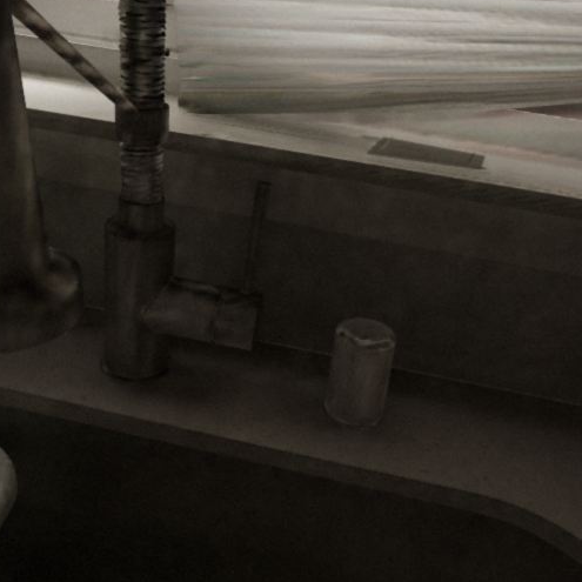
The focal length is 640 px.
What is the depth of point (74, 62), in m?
0.27
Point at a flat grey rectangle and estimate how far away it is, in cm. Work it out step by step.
Position in the image: (429, 154)
Edges: (375, 145), (482, 159)
Size in pixels = √((482 − 375)² + (159 − 145)²) = 108 px
Actual size ≈ 7.9 cm
Distance = focal length × actual size / size in pixels = 640 × 7.9 / 108 = 46.8 cm
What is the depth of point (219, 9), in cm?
46.2
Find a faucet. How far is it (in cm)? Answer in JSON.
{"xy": [145, 246], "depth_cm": 41.9}
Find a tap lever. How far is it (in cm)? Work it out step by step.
Position in the image: (245, 306)
Edges: (232, 346), (265, 181)
Size in pixels = √((265 − 232)² + (346 − 181)²) = 168 px
Actual size ≈ 11.5 cm
Distance = focal length × actual size / size in pixels = 640 × 11.5 / 168 = 43.8 cm
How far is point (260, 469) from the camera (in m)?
0.44
